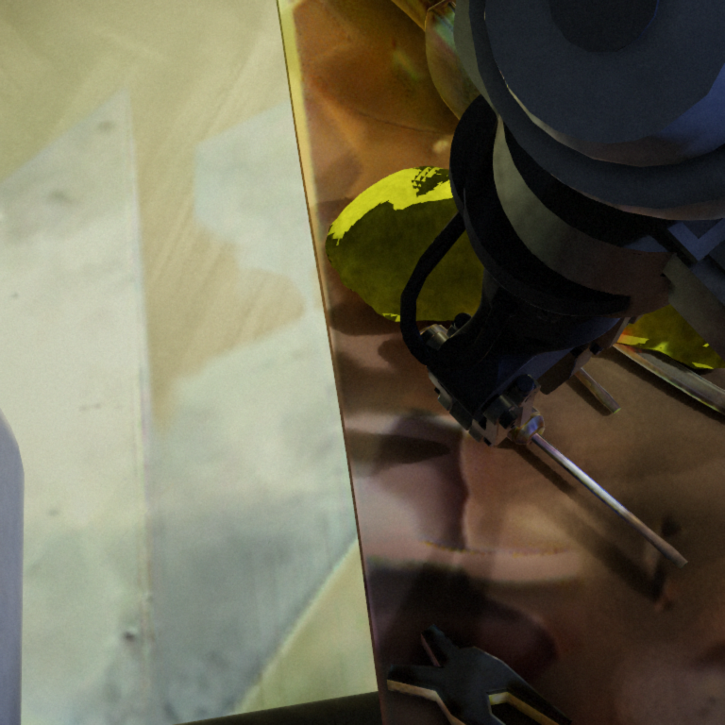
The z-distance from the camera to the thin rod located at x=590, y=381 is 56.2 centimeters.
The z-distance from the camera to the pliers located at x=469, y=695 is 47.8 centimeters.
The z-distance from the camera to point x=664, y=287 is 32.1 centimeters.
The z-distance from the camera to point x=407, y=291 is 37.3 centimeters.
